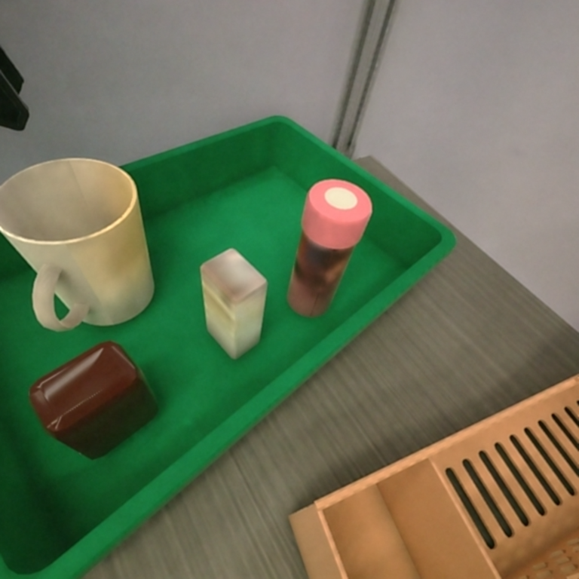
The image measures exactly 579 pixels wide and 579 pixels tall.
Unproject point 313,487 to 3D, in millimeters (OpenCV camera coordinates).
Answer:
(16, 135, 234)

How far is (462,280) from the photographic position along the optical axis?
36.7cm

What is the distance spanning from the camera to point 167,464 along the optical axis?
0.748 feet

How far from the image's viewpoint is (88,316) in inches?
10.32

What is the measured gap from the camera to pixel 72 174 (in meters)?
0.241

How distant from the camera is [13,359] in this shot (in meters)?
0.254

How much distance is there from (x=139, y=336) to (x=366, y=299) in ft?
0.674

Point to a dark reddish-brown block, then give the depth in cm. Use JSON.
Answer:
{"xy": [100, 403], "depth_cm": 17.9}

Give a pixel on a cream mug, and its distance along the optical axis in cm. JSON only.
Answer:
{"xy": [86, 266], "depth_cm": 21.3}

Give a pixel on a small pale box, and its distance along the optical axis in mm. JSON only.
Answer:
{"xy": [231, 286], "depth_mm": 213}

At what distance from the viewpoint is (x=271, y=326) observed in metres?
0.300

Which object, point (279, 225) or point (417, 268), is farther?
point (279, 225)

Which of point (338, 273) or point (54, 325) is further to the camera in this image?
point (338, 273)

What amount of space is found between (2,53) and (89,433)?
21.2 cm

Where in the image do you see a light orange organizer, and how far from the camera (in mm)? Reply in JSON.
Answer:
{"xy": [380, 531], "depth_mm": 217}

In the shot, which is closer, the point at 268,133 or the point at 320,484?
the point at 320,484

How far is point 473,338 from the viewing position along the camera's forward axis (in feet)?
1.066

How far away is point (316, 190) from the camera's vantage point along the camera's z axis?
0.746 ft

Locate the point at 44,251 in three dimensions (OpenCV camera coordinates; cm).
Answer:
(-14.0, -2.2, 19.6)

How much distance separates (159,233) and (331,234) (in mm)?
201

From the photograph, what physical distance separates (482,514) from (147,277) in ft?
0.965
